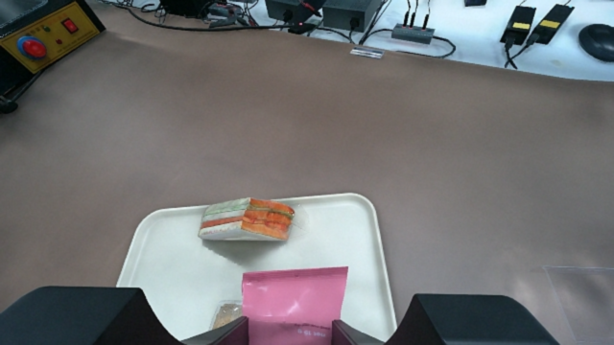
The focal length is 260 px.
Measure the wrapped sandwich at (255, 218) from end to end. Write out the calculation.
Actual span ~ 15.9 cm
Opposite edges: (201, 218), (309, 218)
Span in pixels = 309 - 201 = 108 px
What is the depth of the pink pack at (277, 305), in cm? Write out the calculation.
Actual span ~ 5.1 cm
Opposite edges: (241, 305), (341, 305)
Span in pixels = 341 - 241 = 100 px
Distance = focal length * actual span / span in pixels = 260 * 5.1 / 100 = 13.3 cm
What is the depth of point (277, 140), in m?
0.497
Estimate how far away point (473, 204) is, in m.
0.381
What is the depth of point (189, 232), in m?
0.410
